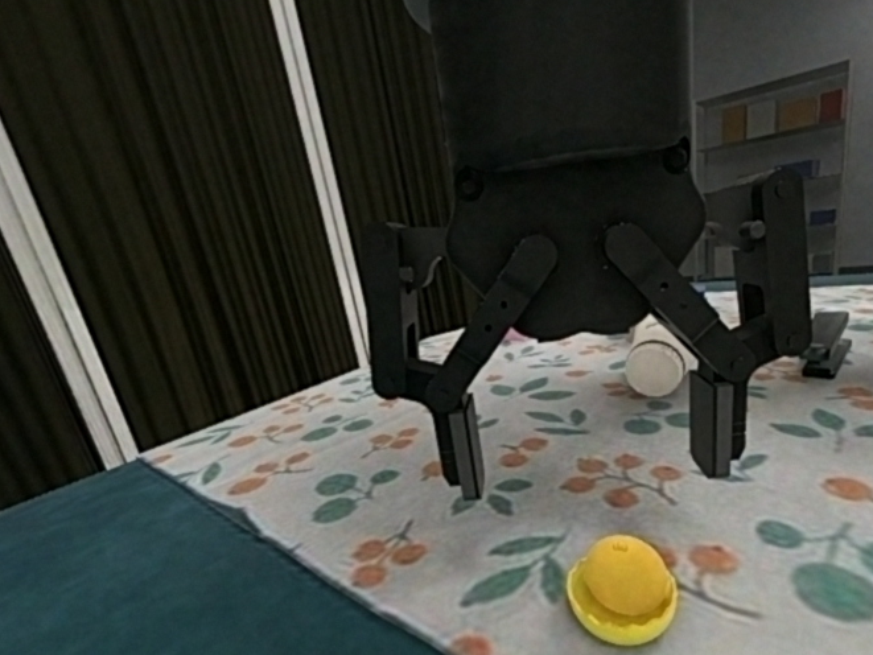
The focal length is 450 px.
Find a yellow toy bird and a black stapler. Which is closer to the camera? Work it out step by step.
Yellow toy bird: at (638, 571), depth ≈ 18.8 cm
Black stapler: at (819, 355), depth ≈ 42.0 cm
Compare the depths: 18.8 < 42.0
Closer: yellow toy bird
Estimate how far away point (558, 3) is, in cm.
10.1
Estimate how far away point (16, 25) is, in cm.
60.9
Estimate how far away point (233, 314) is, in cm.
86.4
